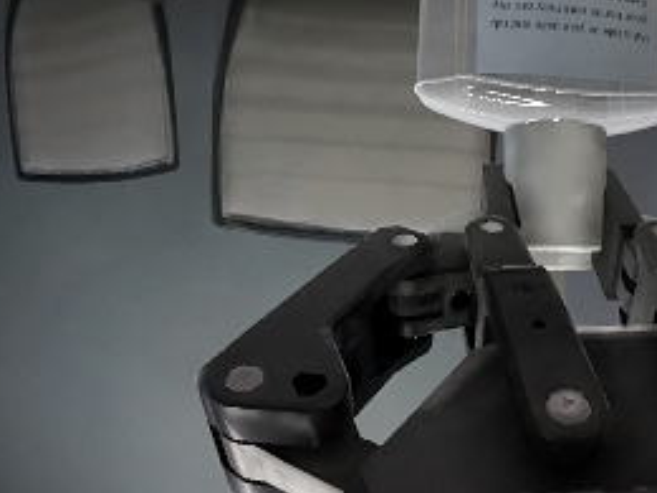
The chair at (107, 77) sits 46.1 inches from the camera.
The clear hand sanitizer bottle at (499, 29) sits 5.2 inches from the camera.
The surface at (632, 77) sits 5.0 inches from the camera.
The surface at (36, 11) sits 47.0 inches from the camera.
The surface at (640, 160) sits 56.1 inches from the camera.
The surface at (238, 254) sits 65.5 inches from the camera.
